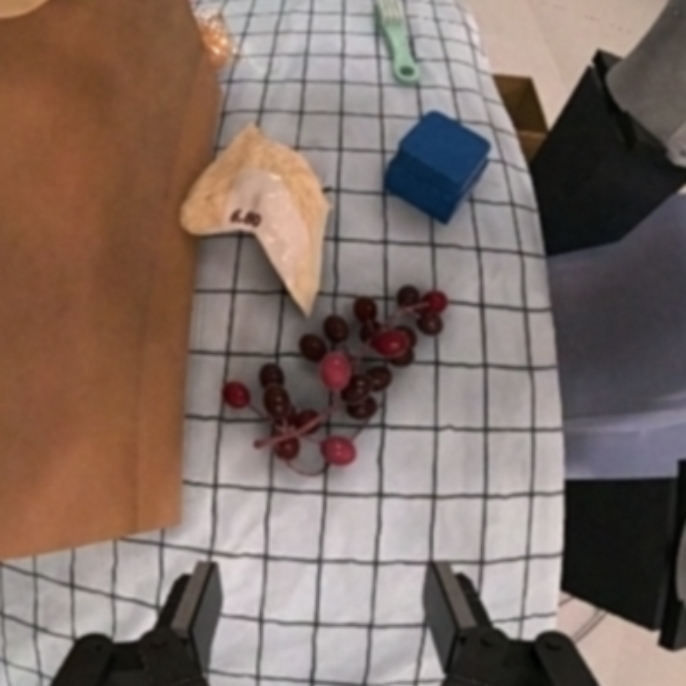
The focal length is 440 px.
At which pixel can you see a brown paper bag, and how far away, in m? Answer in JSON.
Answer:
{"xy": [50, 4], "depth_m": 0.097}

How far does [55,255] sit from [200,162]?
0.735 feet

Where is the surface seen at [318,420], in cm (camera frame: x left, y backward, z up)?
(1.5, -27.2, -4.8)

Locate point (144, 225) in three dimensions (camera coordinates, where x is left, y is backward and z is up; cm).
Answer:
(11.8, -24.0, 7.2)

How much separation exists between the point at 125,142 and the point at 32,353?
0.119m

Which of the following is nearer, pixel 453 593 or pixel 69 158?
pixel 453 593

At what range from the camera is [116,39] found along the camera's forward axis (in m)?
0.157

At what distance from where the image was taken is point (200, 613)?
0.109m

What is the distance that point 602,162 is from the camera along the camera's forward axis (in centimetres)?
44.2

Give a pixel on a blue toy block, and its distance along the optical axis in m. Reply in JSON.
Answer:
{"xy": [448, 164], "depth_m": 0.300}

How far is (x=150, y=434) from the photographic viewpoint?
0.245m

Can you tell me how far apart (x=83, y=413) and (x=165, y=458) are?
101mm

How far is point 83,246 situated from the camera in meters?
0.164

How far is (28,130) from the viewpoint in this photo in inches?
4.40

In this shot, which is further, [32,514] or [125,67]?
[125,67]

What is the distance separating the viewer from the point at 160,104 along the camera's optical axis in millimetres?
241

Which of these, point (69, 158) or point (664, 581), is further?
point (664, 581)

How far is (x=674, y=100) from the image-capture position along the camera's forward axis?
33.2 centimetres

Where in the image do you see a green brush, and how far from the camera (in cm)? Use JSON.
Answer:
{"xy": [383, 9], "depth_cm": 40.3}

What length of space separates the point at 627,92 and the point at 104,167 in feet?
1.723

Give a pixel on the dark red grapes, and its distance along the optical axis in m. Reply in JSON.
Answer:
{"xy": [402, 350], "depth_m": 0.282}
